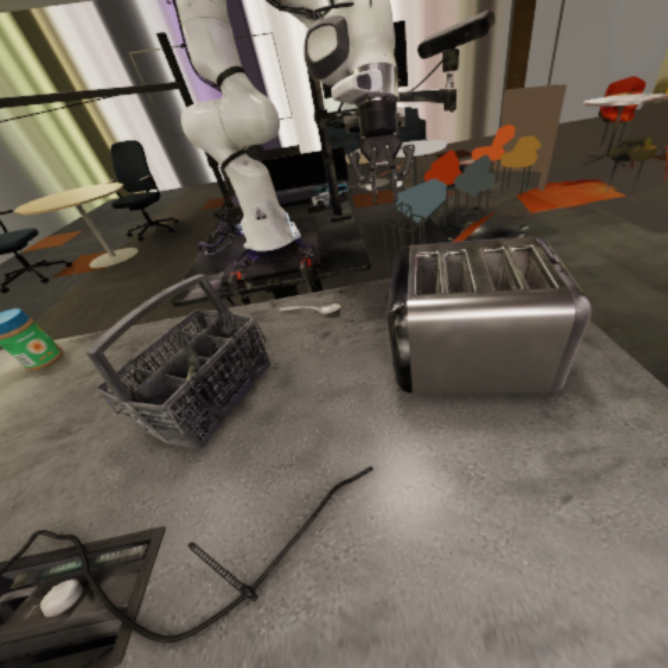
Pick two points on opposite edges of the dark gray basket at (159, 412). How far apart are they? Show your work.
Actual size ≈ 22.5 cm
Opposite edges: (127, 314), (233, 409)
Size in pixels = √((233 - 127)² + (409 - 314)²) = 142 px
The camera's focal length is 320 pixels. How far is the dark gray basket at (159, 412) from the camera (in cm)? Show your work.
Distance = focal length · actual size / size in pixels = 320 · 22.5 / 142 = 50.7 cm
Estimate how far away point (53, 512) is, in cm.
47.6
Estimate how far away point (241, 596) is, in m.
0.36
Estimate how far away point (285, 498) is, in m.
0.45
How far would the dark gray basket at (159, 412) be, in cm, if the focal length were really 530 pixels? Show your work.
Distance = focal length · actual size / size in pixels = 530 · 22.5 / 142 = 84.0 cm
